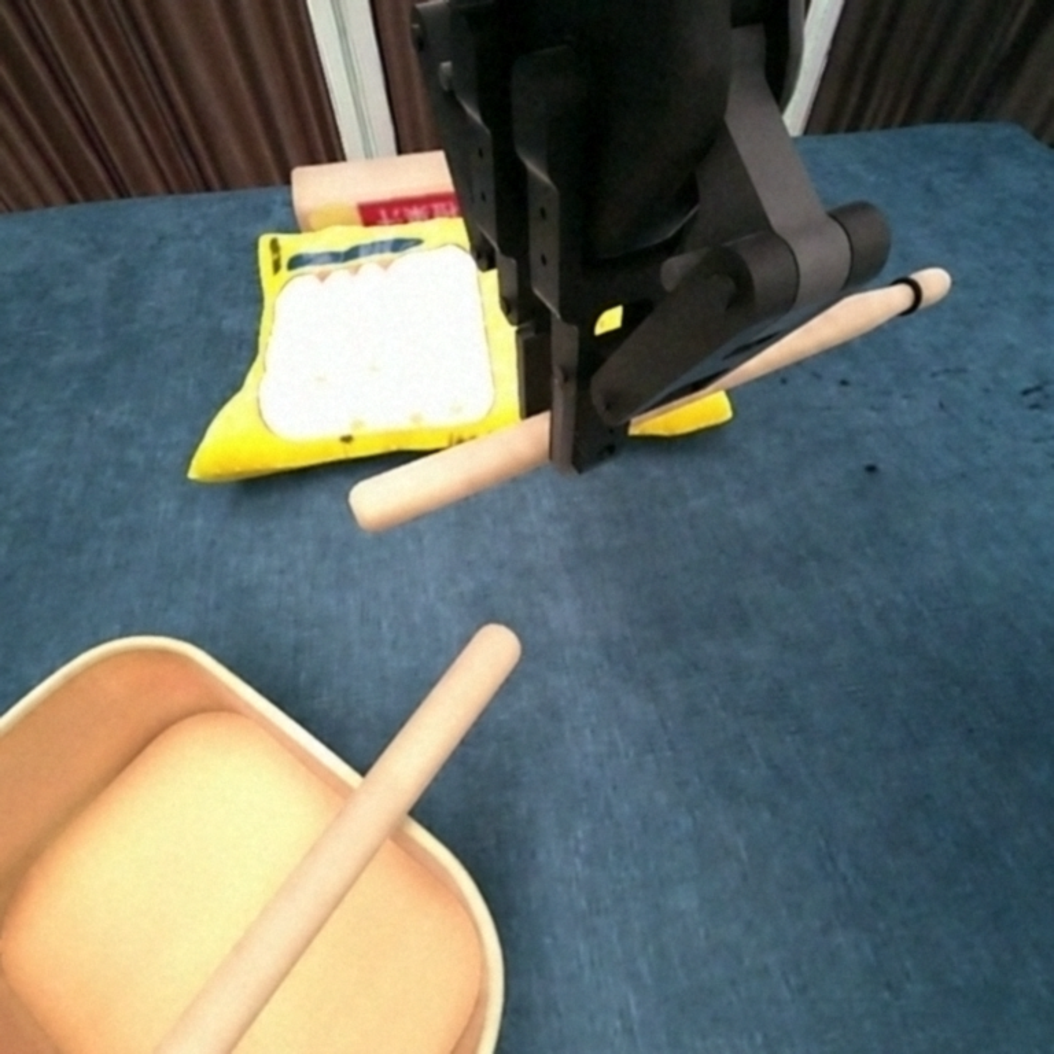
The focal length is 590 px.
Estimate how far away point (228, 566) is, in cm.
26.9
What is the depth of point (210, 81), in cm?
52.7
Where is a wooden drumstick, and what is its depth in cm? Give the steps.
Pixel: (494, 467)
Edges: (447, 450), (465, 496)
Span in the image = sqrt((465 - 447)^2 + (496 - 450)^2) = 49 px
True span: about 1.5 cm
Distance = focal length * true span / span in the image = 590 * 1.5 / 49 = 18.1 cm
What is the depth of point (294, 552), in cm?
27.3
